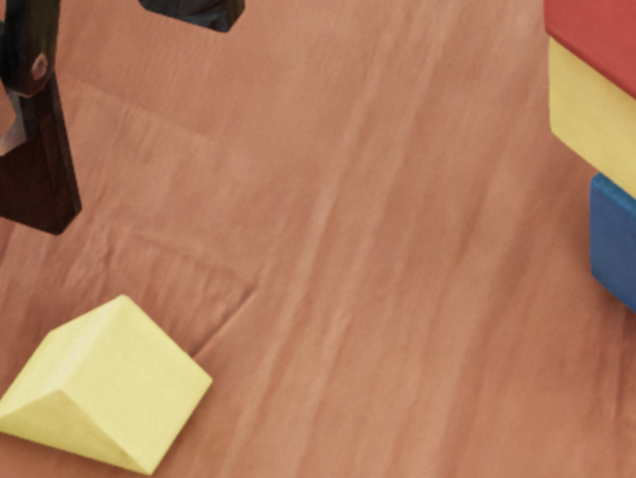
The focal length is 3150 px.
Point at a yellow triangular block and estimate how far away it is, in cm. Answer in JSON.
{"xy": [116, 407], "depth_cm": 66.2}
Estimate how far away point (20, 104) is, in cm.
57.2
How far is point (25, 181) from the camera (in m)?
0.588
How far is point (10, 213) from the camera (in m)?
0.597
